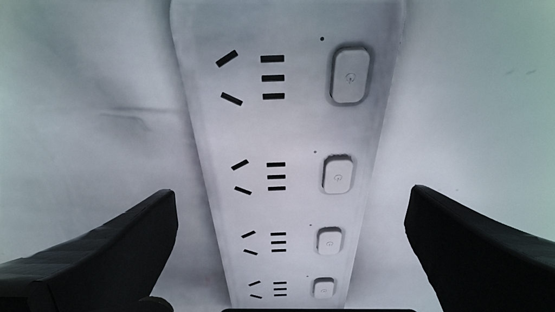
Relative to my gripper, is the spot at 387,145 on the left or the right? Answer in JSON. -> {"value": "right"}
Does the spot at 415,52 lie closer than 0.05 m to the tips of the claw? Answer in JSON. -> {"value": false}
How much distance separates the camera from the spot at 387,145 in meters? Round it. Answer in JSON. -> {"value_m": 0.15}
